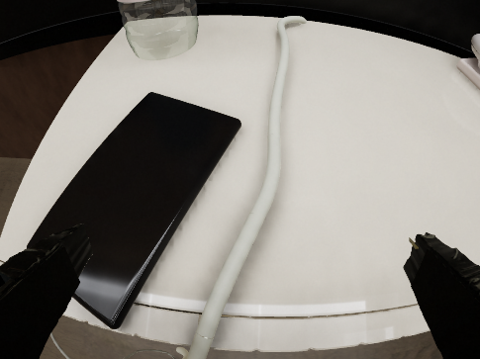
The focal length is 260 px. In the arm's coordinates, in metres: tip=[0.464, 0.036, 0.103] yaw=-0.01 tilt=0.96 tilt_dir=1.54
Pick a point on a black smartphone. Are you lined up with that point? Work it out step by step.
Black smartphone: pixel (140, 214)
Where the gripper would land if lowered vertically: (242, 278)
Offset right in the image ≈ -0.052 m
Offset up in the image ≈ 0.028 m
Image right, in the arm's axes = (cos(yaw), sin(yaw)) = (cos(-0.01), sin(-0.01)) = (1.000, -0.010)
Image up, in the arm's axes = (-sin(yaw), cos(yaw)) = (0.010, 1.000)
Move = offset right × image right + offset up × image up = -0.052 × (1.000, -0.010) + 0.028 × (0.010, 1.000) = (-0.052, 0.029) m
Goal = tip + move = (0.464, 0.036) + (-0.052, 0.029) = (0.412, 0.065) m
Length of the move = √((-0.052)² + 0.029²) = 0.060 m
Lined up (within 0.02 m)? 0.060 ≥ 0.02, so no
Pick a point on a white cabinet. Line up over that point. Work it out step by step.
White cabinet: pixel (404, 317)
Where the gripper would land if lowered vertically: (242, 278)
Offset right in the image ≈ 0.081 m
Offset up in the image ≈ -0.027 m
Image right, in the arm's axes = (cos(yaw), sin(yaw)) = (cos(-0.01), sin(-0.01)) = (1.000, -0.010)
Image up, in the arm's axes = (-sin(yaw), cos(yaw)) = (0.010, 1.000)
Move = offset right × image right + offset up × image up = 0.081 × (1.000, -0.010) + (-0.027) × (0.010, 1.000) = (0.081, -0.028) m
Goal = tip + move = (0.464, 0.036) + (0.081, -0.028) = (0.545, 0.008) m
Length of the move = √(0.081² + (-0.028)²) = 0.086 m
Lined up already (within 0.02 m)? 0.086 ≥ 0.02, so no
